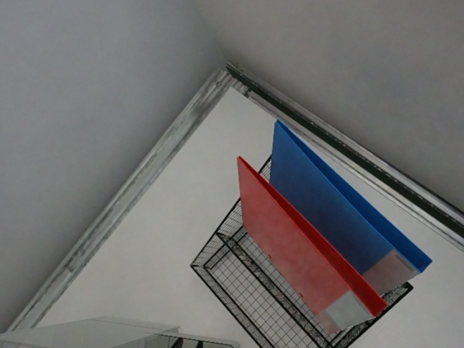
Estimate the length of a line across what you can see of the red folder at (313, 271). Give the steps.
True size ≈ 24.1 cm
Edge pixels: (240, 192), (361, 322)
Size in the image = √((361 − 240)² + (322 − 192)²) = 178 px
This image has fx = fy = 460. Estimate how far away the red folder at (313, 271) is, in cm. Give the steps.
Depth = focal length × true size / size in the image = 460 × 24.1 / 178 = 62.3 cm
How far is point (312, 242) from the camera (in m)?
0.559
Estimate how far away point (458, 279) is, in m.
0.783
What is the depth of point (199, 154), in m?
0.943
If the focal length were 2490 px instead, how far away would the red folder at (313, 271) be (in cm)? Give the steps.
Depth = focal length × true size / size in the image = 2490 × 24.1 / 178 = 337.1 cm
